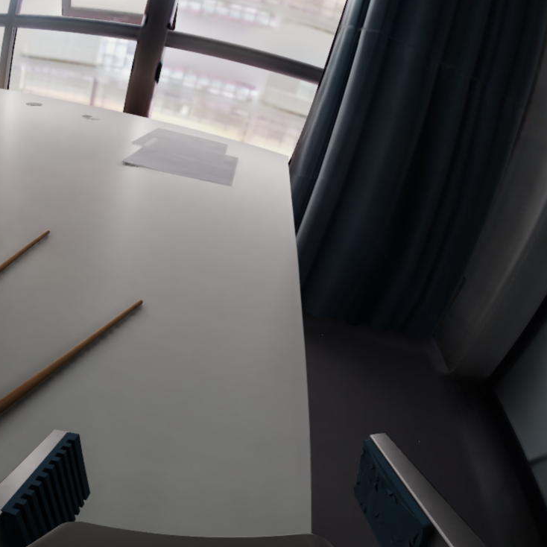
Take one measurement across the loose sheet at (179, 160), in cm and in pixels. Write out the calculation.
True size ≈ 19.4 cm
Endpoints: (136, 151), (235, 172)
Apparent size = √((235 - 136)² + (172 - 151)²) = 101 px
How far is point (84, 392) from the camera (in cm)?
19.4
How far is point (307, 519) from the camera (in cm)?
14.9
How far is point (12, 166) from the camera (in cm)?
46.0
